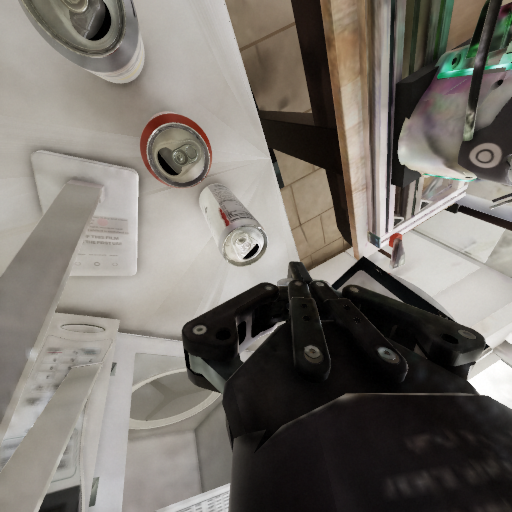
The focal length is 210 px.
Align with the silver can at 227,220: left or right? -> left
Are my finger tips less than 7 cm off from the red can at 186,157? Answer yes or no. -> No.
To line the hand up with the point at 340,9, how far left or right, and how far up or down? Use centimetres. Number only. Count right and up as positive. -> [7.7, 27.7]
To point the jaws dead-on at the point at 350,24, how much should they move horizontally and vertically in the gripper's frame? Use centimetres. Number only. Positive means right and up. -> [9.5, 26.8]
How much further along its pointing direction must the tool tip go to reach the level of the silver can at 227,220? Use centimetres. Number only. -> 7.1
Going by the picture from the wrist, should the gripper shift up or shift down to point at the silver can at 227,220? -> up
Give the depth of the point at 340,9 relative to the camera. Use centimetres. Number only. -> 26.6
